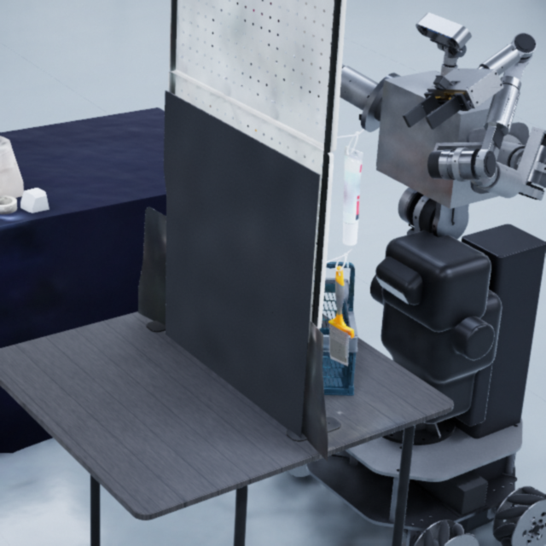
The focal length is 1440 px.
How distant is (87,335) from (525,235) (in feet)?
3.870

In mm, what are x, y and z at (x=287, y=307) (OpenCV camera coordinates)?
(30, 73, 3054)

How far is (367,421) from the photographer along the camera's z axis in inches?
126.17

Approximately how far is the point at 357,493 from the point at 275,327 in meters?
0.961

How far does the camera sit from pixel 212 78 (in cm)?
316.8

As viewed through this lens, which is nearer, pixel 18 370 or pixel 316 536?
pixel 18 370

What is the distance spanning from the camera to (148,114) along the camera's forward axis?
194.39 inches

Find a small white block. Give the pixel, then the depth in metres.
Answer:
(40, 200), 4.140 metres

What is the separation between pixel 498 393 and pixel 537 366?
3.562 ft

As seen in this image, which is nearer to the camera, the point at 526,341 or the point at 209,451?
the point at 209,451

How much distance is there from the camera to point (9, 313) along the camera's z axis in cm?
416.4

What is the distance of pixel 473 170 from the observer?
2.943 metres

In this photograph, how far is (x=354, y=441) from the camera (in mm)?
3131

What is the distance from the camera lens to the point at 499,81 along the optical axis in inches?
114.90

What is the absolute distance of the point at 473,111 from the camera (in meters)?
3.424

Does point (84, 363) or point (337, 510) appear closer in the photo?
point (84, 363)

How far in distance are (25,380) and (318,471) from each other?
3.396ft

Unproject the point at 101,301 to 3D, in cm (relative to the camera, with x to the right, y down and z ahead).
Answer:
(-51.6, 8.6, 431.7)
